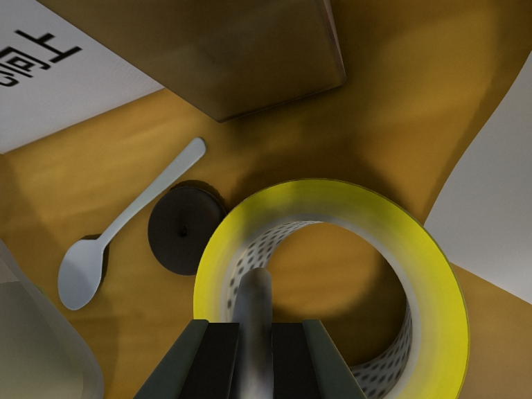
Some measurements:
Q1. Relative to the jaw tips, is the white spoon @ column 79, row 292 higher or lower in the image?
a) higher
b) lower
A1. a

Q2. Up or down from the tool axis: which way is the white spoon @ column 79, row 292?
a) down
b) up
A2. a

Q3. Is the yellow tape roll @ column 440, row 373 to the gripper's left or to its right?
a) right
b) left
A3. a

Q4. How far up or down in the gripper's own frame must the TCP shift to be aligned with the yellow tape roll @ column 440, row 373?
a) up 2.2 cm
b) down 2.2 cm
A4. b

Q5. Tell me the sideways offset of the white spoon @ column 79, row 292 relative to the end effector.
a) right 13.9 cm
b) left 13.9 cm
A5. b

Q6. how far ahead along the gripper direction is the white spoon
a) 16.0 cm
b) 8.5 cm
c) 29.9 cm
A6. a

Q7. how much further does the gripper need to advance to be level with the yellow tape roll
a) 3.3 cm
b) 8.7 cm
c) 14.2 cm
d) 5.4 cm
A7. a

